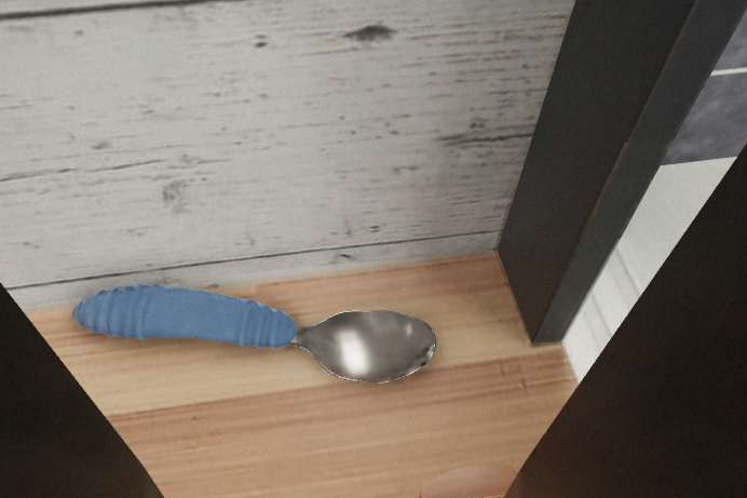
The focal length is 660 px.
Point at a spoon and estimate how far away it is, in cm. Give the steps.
Position in the image: (390, 360)
Edges: (72, 311), (433, 353)
Span in pixels = sqrt((433 - 72)**2 + (353 - 311)**2) = 363 px
Physical span ~ 13.5 cm
Distance from the camera = focal length * physical span / span in pixels = 660 * 13.5 / 363 = 24.5 cm
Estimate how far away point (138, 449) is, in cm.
22.9
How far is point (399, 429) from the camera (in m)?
0.234
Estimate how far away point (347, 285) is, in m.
0.267
